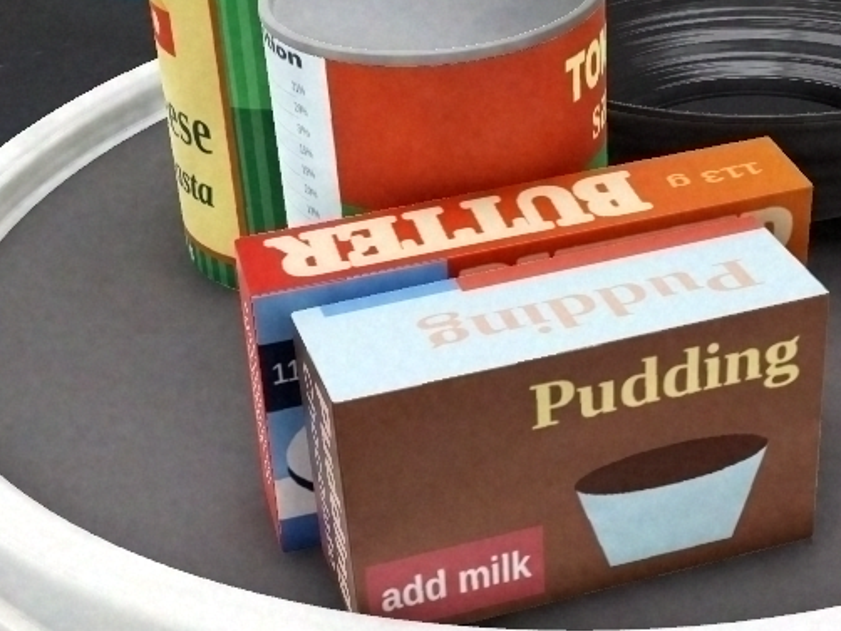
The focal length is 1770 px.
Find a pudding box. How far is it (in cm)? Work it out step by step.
Position in the image: (521, 481)
Endpoints: (313, 481), (823, 374)
Span in the image = √((823 - 313)² + (481 - 374)²) = 521 px
Real span ≈ 8.6 cm
Depth = focal length · real span / span in the image = 1770 · 8.6 / 521 = 29.2 cm
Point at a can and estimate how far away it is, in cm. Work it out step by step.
Position in the image: (451, 14)
Endpoints: (269, 89), (606, 42)
Span in the image = √((606 - 269)² + (89 - 42)²) = 340 px
Real span ≈ 6.1 cm
Depth = focal length · real span / span in the image = 1770 · 6.1 / 340 = 31.8 cm
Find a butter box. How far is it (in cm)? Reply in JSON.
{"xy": [691, 196], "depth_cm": 30.7}
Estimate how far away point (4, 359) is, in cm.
38.4
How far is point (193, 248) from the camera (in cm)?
40.7
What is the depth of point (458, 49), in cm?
29.9
